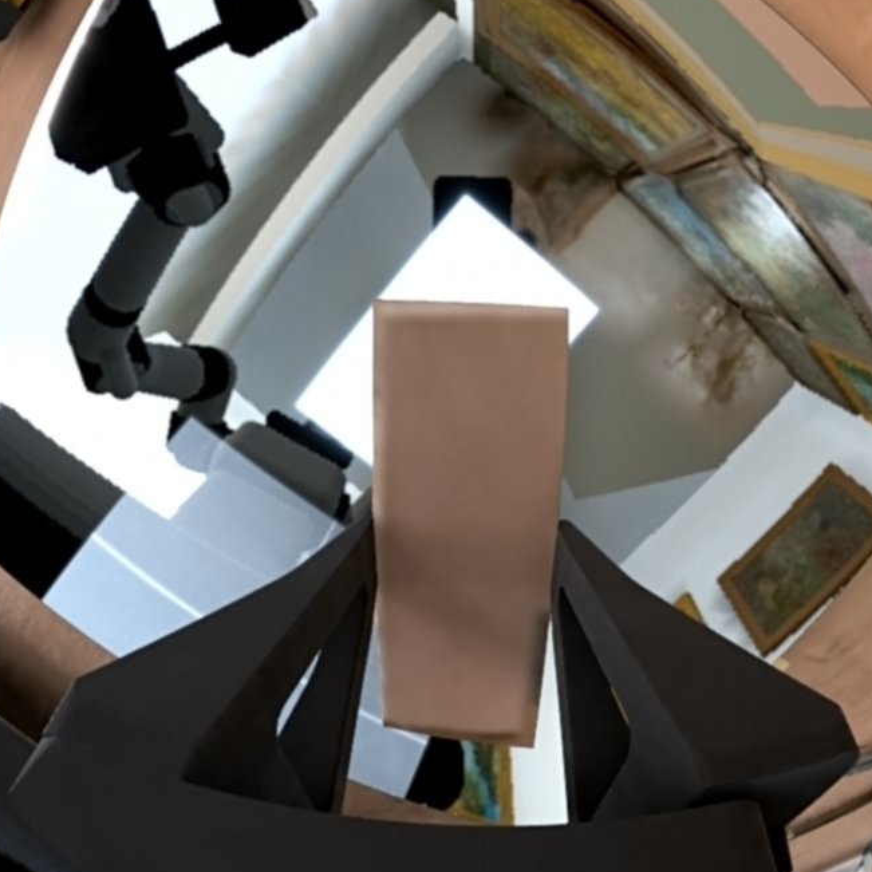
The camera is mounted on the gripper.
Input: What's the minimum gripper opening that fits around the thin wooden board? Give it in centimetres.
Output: 3.8 centimetres
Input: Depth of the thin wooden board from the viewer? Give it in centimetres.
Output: 12.0 centimetres
